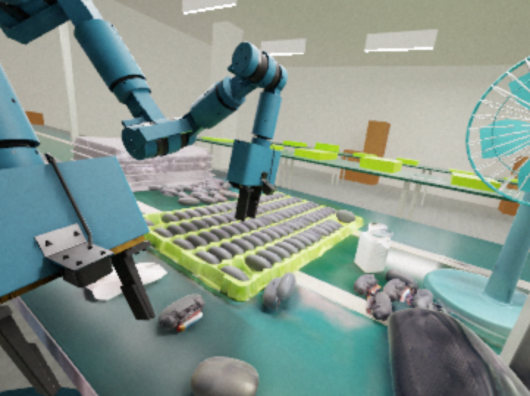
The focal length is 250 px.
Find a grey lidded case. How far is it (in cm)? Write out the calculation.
Position in the image: (171, 317)
Edge pixels: (174, 302), (190, 325)
Size in the image = √((190 − 174)² + (325 − 302)²) = 28 px
True size ≈ 3.9 cm
Distance = focal length × true size / size in the image = 250 × 3.9 / 28 = 34.8 cm
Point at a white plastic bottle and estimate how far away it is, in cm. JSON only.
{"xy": [379, 235], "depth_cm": 49.4}
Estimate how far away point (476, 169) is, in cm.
43.7
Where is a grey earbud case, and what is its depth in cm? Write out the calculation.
Position in the image: (223, 379)
Edge pixels: (190, 382), (258, 382)
Size in the image = 258 − 190 = 68 px
True size ≈ 6.7 cm
Distance = focal length × true size / size in the image = 250 × 6.7 / 68 = 24.6 cm
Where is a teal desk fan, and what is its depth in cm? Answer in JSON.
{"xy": [491, 299], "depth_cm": 47.2}
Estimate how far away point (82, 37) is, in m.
0.517
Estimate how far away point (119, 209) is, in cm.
23.8
